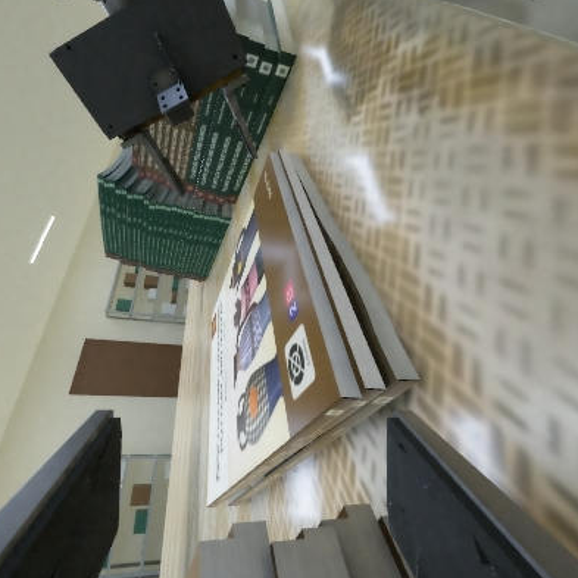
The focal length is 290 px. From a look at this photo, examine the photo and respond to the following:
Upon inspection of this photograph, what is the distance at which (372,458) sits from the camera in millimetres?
165

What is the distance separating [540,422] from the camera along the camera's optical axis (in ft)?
0.343

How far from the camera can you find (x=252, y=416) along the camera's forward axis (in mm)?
216

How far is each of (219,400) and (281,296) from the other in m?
0.183

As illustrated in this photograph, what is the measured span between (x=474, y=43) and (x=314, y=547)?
0.181 m

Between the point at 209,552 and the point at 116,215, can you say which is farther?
the point at 116,215

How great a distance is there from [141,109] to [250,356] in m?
0.244

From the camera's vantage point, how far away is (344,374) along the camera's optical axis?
0.130 meters

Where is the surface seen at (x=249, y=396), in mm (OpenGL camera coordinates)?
(-34, -71, -227)

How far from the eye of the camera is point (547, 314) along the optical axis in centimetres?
10.1

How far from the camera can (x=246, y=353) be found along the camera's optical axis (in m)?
0.245

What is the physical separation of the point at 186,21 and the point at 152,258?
53.6 cm

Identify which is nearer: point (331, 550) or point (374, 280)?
point (331, 550)

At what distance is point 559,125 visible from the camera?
94mm

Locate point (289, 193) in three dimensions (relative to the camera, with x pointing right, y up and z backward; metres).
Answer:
(-0.003, 0.075, -0.207)

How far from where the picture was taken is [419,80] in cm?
13.8

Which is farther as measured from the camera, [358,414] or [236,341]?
[236,341]
